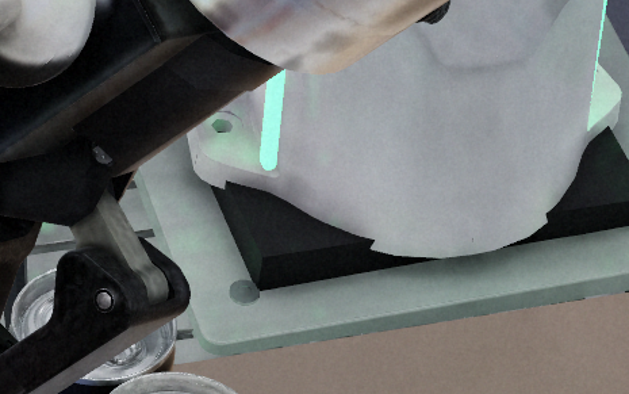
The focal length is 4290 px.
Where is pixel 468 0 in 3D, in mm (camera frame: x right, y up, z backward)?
(60, 76, -1665)

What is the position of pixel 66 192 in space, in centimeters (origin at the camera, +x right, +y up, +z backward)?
(-5.8, 0.1, -100.6)

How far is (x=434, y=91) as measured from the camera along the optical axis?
66.87 inches

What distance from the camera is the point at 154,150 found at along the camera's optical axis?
39.57 inches

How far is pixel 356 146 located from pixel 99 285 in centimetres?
72.2

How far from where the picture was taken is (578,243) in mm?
1774

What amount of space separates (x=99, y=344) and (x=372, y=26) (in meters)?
0.108

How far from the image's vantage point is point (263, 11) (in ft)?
3.105

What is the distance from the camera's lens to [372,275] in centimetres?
174.8

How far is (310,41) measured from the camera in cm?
95.5

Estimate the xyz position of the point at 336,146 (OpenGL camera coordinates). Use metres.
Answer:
(0.009, 0.020, -1.723)

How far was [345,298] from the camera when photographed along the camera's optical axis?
1.737 meters

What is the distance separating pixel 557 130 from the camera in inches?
68.87

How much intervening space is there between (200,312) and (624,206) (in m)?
0.186

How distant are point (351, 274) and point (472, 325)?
0.672 feet

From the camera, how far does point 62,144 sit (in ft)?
3.274
